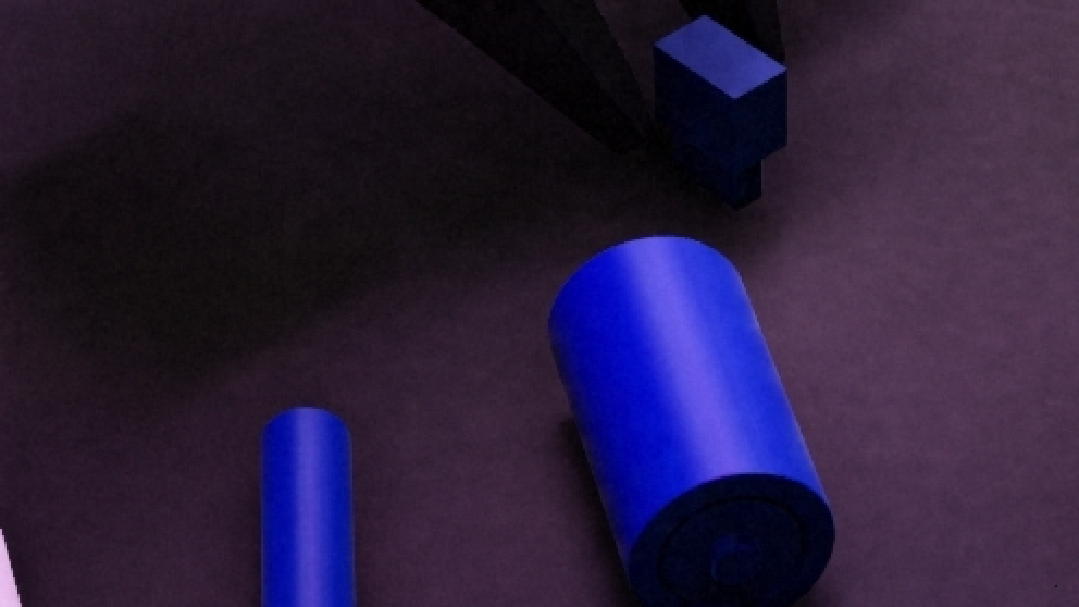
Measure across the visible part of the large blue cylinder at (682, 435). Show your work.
Actual span ≈ 3.2 cm
Opposite edges: (591, 471), (785, 396)
Span in pixels = √((785 - 591)² + (471 - 396)²) = 208 px
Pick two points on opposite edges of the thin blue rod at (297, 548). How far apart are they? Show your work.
Actual span ≈ 1.4 cm
Opposite edges: (261, 548), (354, 548)
Span in pixels = 354 - 261 = 93 px
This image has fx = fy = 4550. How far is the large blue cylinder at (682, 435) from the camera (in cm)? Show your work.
Distance = focal length × actual span / span in pixels = 4550 × 3.2 / 208 = 70.0 cm
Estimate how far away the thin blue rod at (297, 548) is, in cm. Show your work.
Distance = focal length × actual span / span in pixels = 4550 × 1.4 / 93 = 68.5 cm
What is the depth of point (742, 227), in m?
0.780
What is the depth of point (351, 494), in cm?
71.9
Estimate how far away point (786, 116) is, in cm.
77.5
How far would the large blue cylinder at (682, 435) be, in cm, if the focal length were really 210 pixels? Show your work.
Distance = focal length × actual span / span in pixels = 210 × 3.2 / 208 = 3.2 cm
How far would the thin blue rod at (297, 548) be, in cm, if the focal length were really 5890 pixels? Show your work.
Distance = focal length × actual span / span in pixels = 5890 × 1.4 / 93 = 88.7 cm
